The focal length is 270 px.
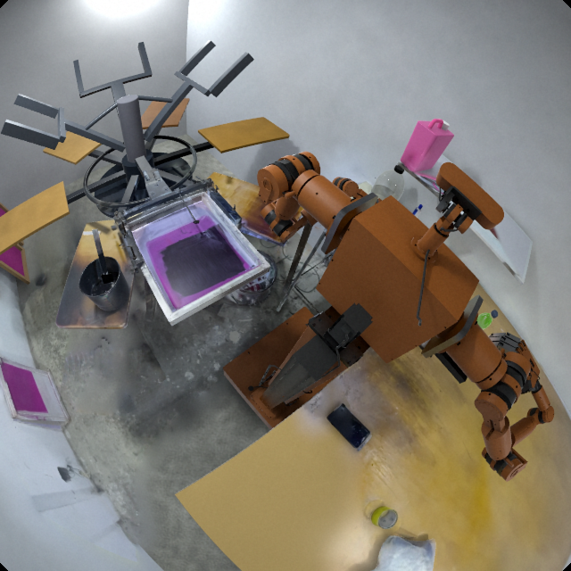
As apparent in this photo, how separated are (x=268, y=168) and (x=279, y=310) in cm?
136.8

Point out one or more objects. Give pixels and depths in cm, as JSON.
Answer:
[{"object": "small yellow cylinder", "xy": [381, 515], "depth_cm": 61.9}, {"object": "black rectangular slab", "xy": [347, 419], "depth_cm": 81.1}, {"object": "printing press", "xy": [144, 193], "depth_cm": 132.1}, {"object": "pink jerrycan", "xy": [434, 139], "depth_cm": 76.4}, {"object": "black ink tub", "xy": [115, 290], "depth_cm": 78.1}]

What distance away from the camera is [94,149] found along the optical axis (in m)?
1.299

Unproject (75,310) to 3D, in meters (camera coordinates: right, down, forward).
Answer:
(-0.782, 0.091, 0.810)

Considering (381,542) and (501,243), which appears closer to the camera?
(381,542)

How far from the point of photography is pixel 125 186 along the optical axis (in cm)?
132.4

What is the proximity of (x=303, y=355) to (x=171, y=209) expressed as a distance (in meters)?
0.869

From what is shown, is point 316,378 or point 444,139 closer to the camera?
point 316,378

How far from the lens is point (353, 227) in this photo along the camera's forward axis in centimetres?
54.8

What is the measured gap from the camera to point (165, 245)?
1.020 metres

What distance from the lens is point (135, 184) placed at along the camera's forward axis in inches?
47.34

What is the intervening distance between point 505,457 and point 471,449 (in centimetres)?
38.1

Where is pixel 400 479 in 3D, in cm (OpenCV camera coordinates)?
(39.9, 67.5, 72.9)

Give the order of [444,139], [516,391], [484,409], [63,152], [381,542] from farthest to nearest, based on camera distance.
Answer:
[63,152] > [444,139] > [381,542] > [484,409] > [516,391]

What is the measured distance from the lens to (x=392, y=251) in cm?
50.7

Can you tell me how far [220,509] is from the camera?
1.997 feet

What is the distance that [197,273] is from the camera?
0.985 m

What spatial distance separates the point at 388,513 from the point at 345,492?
0.557 feet
